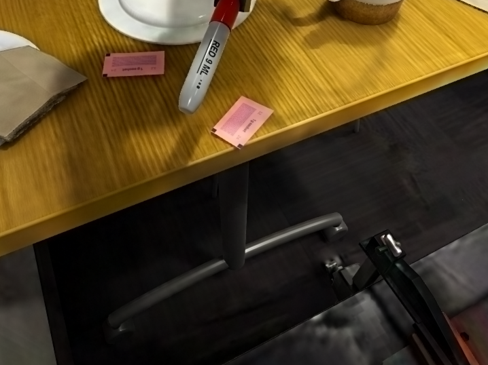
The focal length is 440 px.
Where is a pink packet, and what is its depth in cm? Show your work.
Pixel: (140, 60)
Edge pixels: (104, 65), (164, 62)
Apparent size = √((164 - 104)² + (65 - 62)²) = 60 px
Actual size ≈ 6.1 cm
Distance from the camera = focal length × actual size / apparent size = 440 × 6.1 / 60 = 44.7 cm
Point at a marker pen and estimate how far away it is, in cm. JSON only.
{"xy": [194, 81], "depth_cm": 35.1}
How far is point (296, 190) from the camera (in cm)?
127.5
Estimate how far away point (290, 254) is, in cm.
115.8
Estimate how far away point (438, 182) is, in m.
1.30
